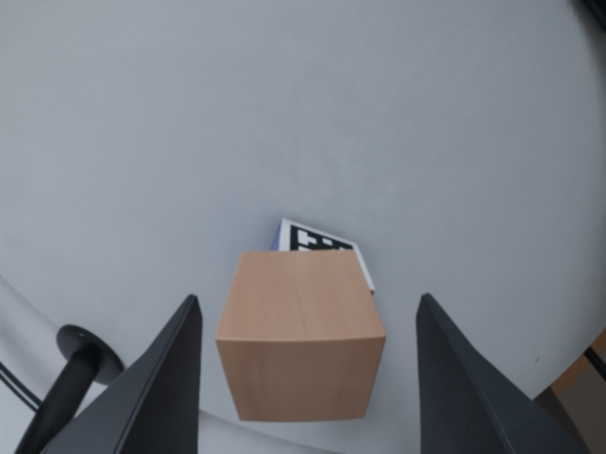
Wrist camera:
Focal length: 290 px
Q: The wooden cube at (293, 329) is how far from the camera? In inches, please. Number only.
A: 2.5
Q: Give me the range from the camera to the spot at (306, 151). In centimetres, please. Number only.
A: 12.8
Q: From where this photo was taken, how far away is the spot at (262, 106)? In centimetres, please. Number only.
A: 12.0
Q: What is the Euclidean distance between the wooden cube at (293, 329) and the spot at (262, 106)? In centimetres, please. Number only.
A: 9.6
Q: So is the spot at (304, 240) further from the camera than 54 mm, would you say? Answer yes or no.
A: yes
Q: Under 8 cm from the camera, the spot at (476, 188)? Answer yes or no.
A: no
